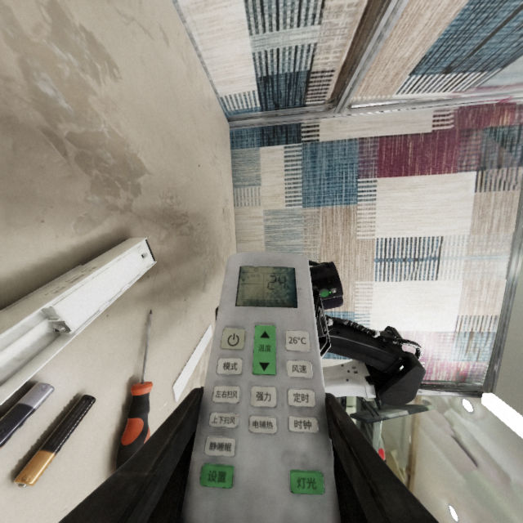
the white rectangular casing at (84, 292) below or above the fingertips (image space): Above.
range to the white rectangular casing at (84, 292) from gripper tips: 5.2 inches.
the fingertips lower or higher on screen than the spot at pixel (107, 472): Higher.
